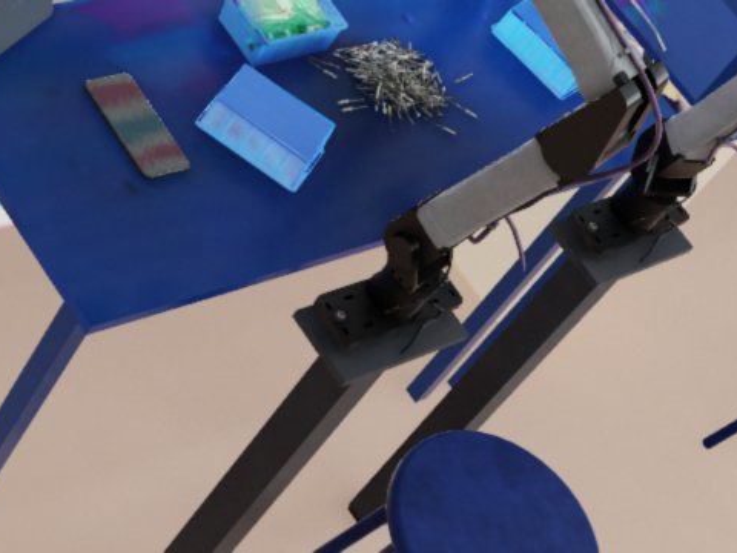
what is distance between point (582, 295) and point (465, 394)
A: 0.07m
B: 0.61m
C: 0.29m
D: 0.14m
C

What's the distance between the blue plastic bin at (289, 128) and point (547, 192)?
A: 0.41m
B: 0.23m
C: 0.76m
A

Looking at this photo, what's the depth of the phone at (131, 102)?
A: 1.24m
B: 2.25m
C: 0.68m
B

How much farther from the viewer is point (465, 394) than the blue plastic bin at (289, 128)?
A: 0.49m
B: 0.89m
A

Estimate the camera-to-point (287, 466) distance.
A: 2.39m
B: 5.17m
A

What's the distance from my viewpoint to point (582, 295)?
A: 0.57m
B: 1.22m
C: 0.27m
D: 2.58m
D

